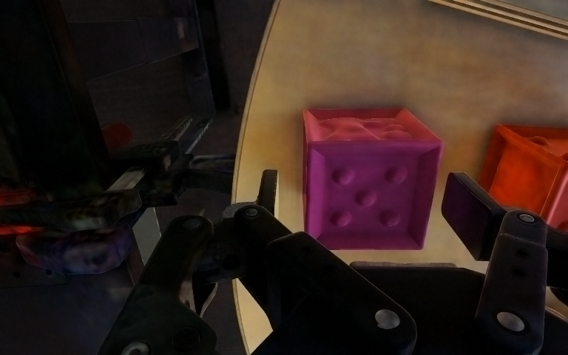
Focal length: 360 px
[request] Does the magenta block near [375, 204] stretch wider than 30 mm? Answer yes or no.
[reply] yes
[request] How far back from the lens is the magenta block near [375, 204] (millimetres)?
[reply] I'd say 161 mm.
